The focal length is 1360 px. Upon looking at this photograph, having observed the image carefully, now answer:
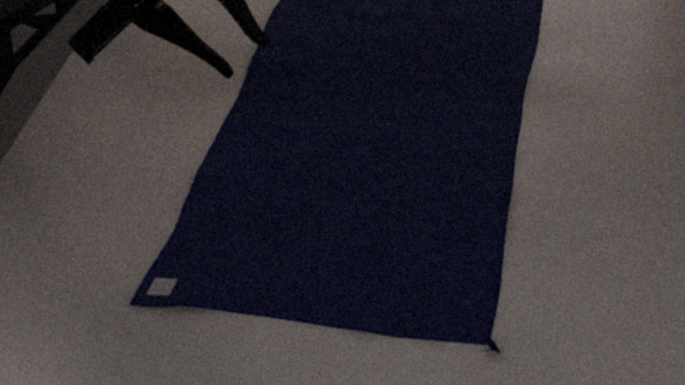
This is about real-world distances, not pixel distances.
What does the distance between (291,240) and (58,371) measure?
8.85 inches

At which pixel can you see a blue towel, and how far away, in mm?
(281, 206), 1177 mm

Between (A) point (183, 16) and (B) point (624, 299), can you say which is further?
(A) point (183, 16)

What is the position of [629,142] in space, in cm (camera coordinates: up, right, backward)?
(4.7, 26.8, -125.8)

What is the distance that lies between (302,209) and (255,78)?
227mm

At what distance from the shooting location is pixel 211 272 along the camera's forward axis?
3.619 ft

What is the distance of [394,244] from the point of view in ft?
3.71

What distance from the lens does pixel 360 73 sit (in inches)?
53.62

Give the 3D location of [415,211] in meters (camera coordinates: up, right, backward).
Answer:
(-0.016, 0.063, -1.167)

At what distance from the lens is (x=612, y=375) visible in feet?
3.29

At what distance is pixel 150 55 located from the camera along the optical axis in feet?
4.57

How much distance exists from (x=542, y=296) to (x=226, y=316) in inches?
9.83

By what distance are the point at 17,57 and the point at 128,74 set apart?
17.5cm

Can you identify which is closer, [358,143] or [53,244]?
[53,244]

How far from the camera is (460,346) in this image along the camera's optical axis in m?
1.03

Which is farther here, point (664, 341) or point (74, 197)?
point (74, 197)

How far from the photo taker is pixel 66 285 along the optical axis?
1093 mm

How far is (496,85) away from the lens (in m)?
1.34
